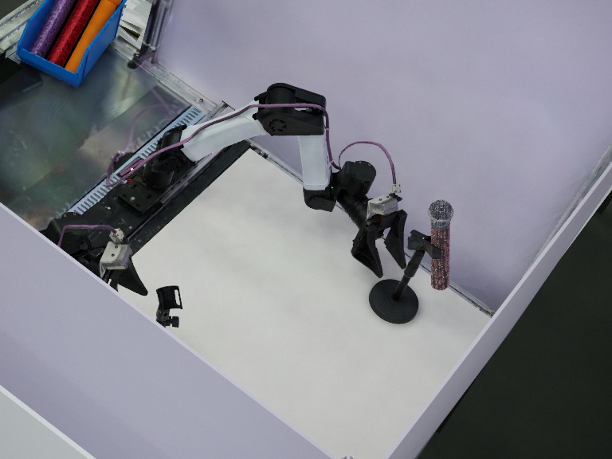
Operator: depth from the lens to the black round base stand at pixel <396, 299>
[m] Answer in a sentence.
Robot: In this image, the depth of the black round base stand at pixel <396, 299> is roughly 3.10 m.
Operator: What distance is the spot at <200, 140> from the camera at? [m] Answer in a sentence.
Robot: The image puts the spot at <200, 140> at a depth of 2.99 m.
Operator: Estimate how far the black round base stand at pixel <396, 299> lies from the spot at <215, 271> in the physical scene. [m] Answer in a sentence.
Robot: The black round base stand at pixel <396, 299> lies at a distance from the spot at <215, 271> of about 0.39 m.
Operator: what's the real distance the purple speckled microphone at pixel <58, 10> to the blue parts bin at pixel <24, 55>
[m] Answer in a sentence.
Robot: distance from the purple speckled microphone at pixel <58, 10> to the blue parts bin at pixel <24, 55> is roughly 0.13 m
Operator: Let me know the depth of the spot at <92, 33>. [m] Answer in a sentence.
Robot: Seen from the camera, the spot at <92, 33> lies at a depth of 3.25 m.
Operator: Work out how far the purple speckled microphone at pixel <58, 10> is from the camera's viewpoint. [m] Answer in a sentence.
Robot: The z-distance from the camera to the purple speckled microphone at pixel <58, 10> is 3.26 m.
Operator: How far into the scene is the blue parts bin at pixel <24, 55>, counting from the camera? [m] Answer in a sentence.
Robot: Relative to the camera, the blue parts bin at pixel <24, 55> sits at a depth of 3.21 m.
